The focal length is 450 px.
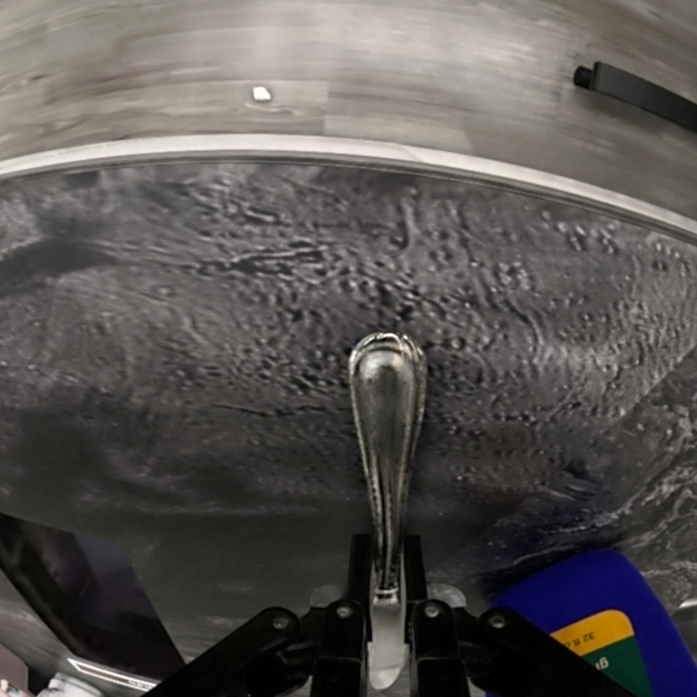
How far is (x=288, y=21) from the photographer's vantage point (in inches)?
30.30

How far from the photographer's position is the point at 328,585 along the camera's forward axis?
13.0 cm

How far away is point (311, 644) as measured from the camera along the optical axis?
0.346ft

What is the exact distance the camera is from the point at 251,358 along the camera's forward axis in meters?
0.14

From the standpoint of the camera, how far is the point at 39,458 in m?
0.17

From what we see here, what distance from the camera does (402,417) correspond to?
0.418 feet

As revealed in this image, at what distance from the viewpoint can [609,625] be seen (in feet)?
0.46

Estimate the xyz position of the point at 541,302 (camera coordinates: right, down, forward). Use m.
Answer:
(0.058, -0.015, 0.127)

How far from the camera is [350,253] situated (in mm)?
125

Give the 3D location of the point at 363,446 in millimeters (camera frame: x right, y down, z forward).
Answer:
(4, 30, 133)

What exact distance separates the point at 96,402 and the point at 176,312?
0.187 ft

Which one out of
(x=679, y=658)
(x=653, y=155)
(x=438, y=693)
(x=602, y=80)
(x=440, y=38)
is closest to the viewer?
(x=438, y=693)

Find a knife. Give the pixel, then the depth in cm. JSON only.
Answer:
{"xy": [377, 369], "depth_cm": 12.2}

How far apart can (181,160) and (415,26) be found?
2.997ft

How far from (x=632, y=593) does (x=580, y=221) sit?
6.27 inches

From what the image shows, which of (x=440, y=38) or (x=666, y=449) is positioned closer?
(x=666, y=449)

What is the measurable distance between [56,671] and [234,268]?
0.57 m

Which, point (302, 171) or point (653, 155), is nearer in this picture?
point (302, 171)
